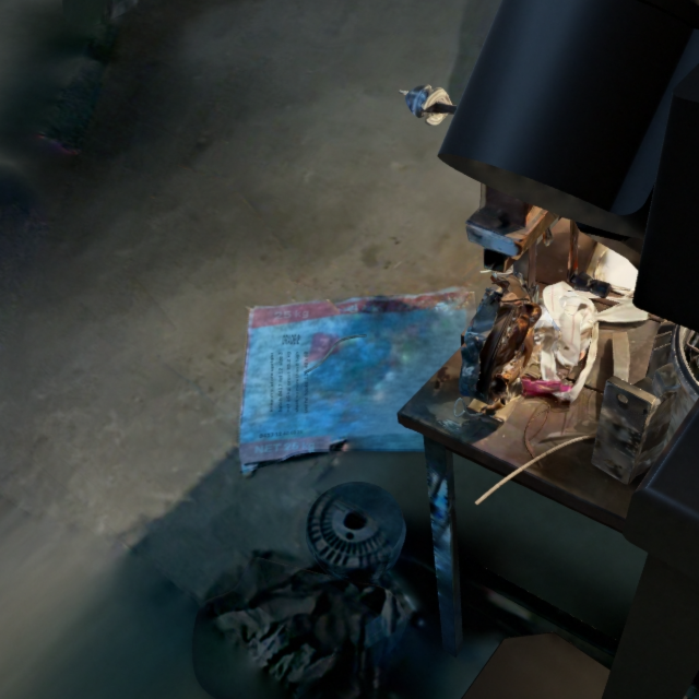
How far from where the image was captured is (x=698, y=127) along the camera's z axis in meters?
0.303

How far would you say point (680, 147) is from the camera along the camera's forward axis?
313 millimetres

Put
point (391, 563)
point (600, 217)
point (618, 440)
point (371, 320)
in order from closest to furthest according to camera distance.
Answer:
point (600, 217), point (618, 440), point (391, 563), point (371, 320)

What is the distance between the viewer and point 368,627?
5.101ft

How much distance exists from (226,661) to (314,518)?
341 millimetres

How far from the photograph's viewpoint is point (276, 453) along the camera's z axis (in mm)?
1922

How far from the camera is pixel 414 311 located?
7.263 feet

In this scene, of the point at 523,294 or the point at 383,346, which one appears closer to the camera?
the point at 523,294

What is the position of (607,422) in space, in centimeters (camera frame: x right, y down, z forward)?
(27.9, 7.8, 81.8)

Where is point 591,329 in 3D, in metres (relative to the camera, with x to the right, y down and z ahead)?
(0.325, -0.027, 1.017)

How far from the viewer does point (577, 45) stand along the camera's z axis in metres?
0.351

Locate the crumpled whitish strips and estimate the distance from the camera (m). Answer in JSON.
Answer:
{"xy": [571, 330], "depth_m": 0.994}

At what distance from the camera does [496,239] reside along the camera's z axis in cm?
77.5

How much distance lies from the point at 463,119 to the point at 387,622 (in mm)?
1354

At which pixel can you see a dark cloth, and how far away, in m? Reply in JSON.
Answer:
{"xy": [271, 609], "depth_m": 1.616}

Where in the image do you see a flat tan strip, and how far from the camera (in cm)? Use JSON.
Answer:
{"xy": [619, 347], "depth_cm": 98.3}

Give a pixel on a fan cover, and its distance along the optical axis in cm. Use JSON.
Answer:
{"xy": [374, 528], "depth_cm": 164.6}

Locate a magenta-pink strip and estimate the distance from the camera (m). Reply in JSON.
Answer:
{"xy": [555, 390], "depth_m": 0.967}

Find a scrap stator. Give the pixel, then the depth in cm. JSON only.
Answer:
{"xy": [495, 369], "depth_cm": 81.6}

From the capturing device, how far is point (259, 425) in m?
1.996

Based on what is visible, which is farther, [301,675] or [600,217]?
[301,675]

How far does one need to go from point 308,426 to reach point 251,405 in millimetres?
192

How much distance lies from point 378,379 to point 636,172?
1682 mm
